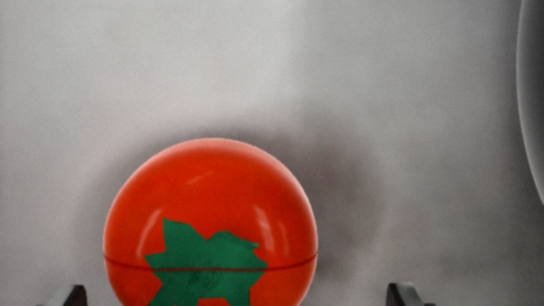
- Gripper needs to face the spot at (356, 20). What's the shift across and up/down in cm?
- Right by 3.5 cm, then up by 8.0 cm
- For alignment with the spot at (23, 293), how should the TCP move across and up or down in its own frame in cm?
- Left by 7.2 cm, then down by 0.9 cm
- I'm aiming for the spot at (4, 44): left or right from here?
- Left
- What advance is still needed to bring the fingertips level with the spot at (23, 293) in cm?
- 1.4 cm
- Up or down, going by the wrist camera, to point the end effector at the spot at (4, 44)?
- Up
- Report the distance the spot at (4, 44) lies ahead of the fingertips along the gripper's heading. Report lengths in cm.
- 1.5 cm
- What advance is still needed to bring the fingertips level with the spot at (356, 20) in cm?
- 1.6 cm
